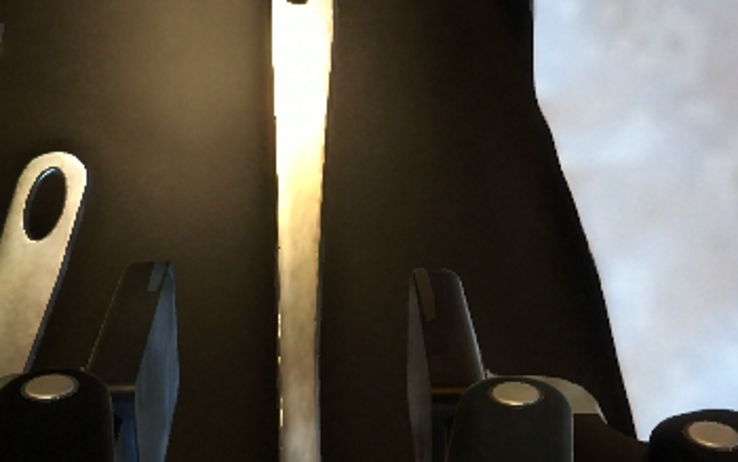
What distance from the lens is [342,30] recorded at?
0.309 meters

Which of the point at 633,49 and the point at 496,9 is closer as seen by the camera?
the point at 633,49

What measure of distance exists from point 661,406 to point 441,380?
5.54 inches

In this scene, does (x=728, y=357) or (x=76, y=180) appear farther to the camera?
(x=76, y=180)

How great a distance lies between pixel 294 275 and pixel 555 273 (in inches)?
2.50

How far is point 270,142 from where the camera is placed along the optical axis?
11.80 inches

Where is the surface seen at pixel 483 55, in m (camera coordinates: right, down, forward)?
(0.029, -0.045, 0.306)

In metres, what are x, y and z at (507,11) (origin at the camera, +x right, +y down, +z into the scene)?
(0.036, -0.057, 0.310)

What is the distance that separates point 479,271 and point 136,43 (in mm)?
107

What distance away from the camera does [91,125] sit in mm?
301

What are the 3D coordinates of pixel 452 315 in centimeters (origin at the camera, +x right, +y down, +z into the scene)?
(1.0, 1.0, 14.6)

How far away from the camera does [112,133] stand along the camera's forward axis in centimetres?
30.1

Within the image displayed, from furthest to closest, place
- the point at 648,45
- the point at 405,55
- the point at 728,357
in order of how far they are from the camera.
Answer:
the point at 405,55 → the point at 648,45 → the point at 728,357

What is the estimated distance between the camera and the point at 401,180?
11.67 inches

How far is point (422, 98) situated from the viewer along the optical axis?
0.303 m

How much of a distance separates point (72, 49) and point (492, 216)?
11.7 cm

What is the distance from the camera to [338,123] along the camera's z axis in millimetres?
301

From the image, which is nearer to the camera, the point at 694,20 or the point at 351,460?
the point at 351,460

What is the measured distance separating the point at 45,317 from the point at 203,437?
4.8cm

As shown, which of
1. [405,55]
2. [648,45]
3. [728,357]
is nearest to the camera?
[728,357]

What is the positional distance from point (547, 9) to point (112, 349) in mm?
167

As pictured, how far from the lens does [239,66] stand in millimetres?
306

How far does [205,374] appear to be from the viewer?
28.2cm
